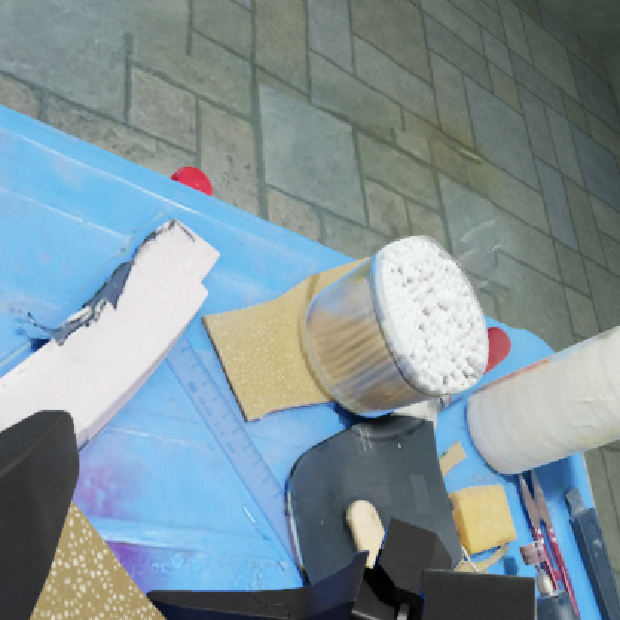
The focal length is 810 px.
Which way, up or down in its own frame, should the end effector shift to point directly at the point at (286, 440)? Down.
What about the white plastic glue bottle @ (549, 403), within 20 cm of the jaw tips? No.
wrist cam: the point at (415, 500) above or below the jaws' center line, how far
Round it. Down by 25 cm.
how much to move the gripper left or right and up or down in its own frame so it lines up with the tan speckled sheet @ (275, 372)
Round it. Left by 5 cm, then down by 16 cm.
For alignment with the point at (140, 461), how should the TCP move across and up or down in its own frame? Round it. Left by 11 cm, then down by 16 cm.
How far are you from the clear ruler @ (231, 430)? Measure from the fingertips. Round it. 32 cm.
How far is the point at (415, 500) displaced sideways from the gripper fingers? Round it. Right by 3 cm.
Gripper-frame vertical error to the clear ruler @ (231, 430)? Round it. Down by 17 cm.
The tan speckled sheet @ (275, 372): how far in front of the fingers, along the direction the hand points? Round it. 31 cm.
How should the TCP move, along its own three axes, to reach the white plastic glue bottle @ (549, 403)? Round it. Right by 12 cm, then down by 21 cm, then forward by 36 cm.
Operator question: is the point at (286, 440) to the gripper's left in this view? Yes.
